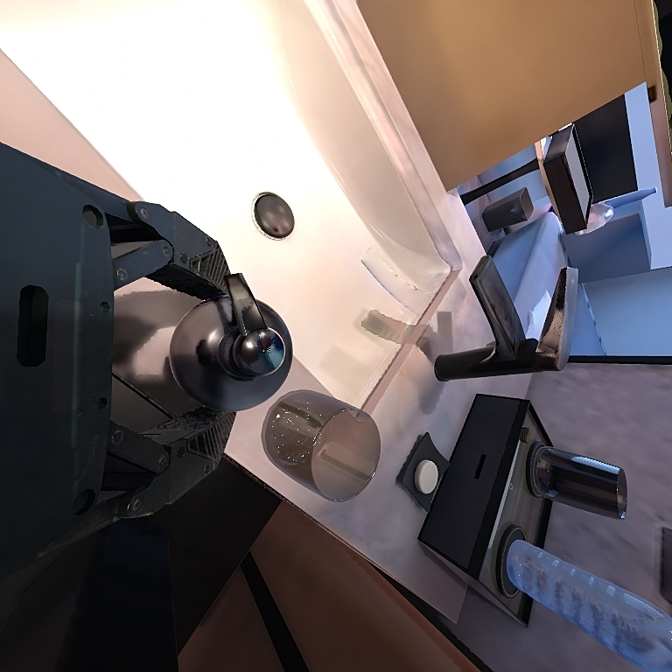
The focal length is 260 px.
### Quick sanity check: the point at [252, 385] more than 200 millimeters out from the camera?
no

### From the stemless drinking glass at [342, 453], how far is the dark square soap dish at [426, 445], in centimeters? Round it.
about 19 centimeters

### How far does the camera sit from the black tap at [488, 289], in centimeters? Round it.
about 27 centimeters

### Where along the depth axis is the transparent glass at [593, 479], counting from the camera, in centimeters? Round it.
about 36 centimeters

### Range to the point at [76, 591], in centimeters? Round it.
about 35 centimeters

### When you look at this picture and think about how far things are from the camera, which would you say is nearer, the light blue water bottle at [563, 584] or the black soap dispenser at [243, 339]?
the black soap dispenser

